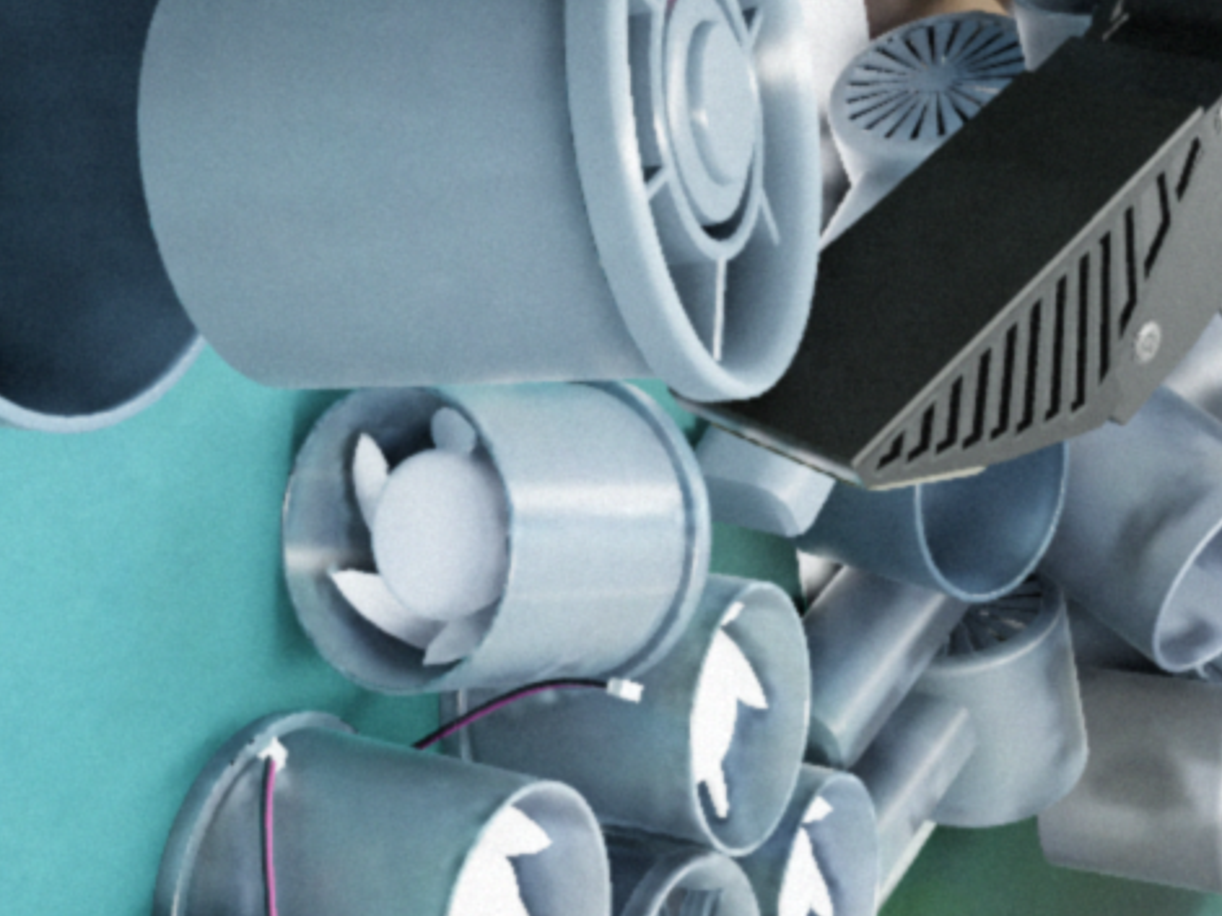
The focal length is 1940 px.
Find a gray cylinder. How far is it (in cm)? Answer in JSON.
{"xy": [361, 89], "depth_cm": 18.6}
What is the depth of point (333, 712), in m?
0.36
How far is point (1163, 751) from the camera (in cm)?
56.3
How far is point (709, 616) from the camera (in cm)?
37.1
